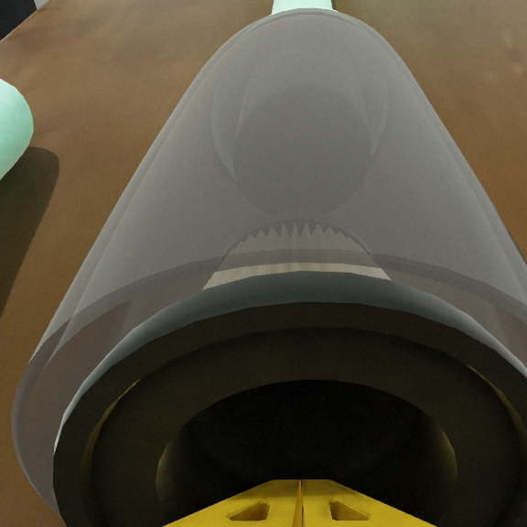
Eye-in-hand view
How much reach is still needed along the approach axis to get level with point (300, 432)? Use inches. 0.8 inches.
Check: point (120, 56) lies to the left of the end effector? Yes.
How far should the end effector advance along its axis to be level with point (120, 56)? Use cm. 29.4 centimetres.
